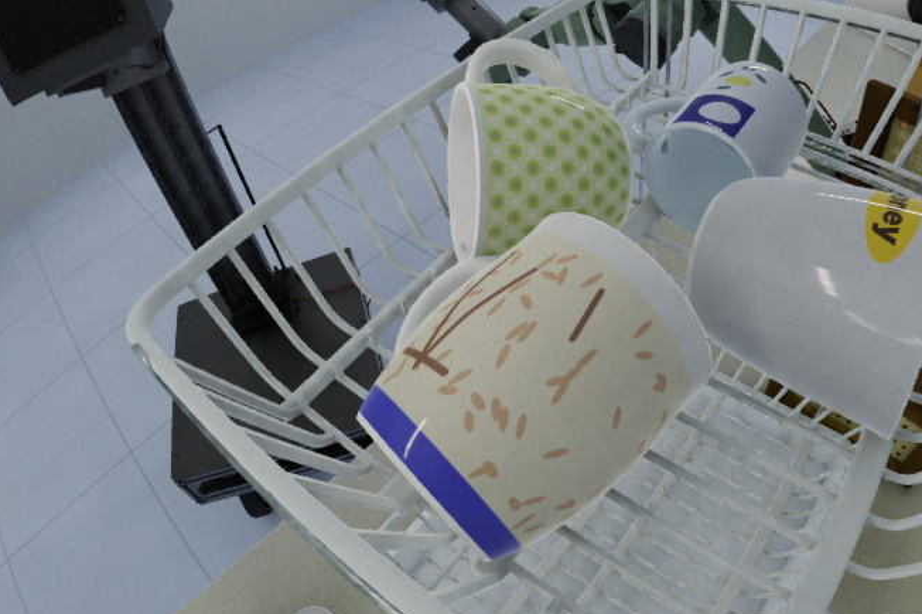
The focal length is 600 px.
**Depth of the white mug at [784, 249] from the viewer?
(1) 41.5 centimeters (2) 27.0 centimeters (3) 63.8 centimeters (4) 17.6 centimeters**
4

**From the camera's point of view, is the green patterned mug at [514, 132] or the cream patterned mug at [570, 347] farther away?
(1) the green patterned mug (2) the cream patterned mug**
1

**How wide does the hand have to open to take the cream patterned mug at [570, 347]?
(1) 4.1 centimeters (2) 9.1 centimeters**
2

